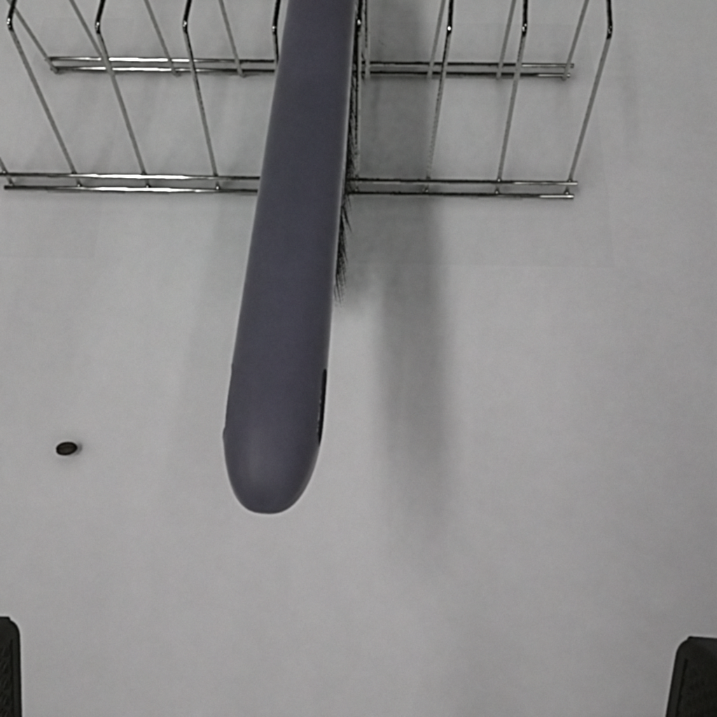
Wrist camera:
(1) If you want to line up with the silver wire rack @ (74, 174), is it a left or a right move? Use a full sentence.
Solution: Measured against the claw, the silver wire rack @ (74, 174) lies left.
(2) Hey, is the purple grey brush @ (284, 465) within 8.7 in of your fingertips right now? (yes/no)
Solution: Yes.
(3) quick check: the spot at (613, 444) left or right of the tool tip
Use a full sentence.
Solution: With respect to the fingers, the spot at (613, 444) is located on the right.
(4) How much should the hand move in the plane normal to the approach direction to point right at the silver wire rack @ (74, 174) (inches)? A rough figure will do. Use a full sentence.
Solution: The gripper should go 6 in to the left and 2 in up.
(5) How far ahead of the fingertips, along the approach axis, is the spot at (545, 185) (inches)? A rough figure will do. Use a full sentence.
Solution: Depth-wise, along the approach, the spot at (545, 185) lies in front of the fingers by 14 in.
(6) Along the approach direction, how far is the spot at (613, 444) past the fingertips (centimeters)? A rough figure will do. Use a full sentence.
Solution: The forward distance from the fingertips along the gripper's pointing direction to the spot at (613, 444) is 27 cm.
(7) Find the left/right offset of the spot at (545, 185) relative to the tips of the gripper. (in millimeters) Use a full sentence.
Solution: The left-right offset of the spot at (545, 185) with respect to the end effector is 96 mm to the right.
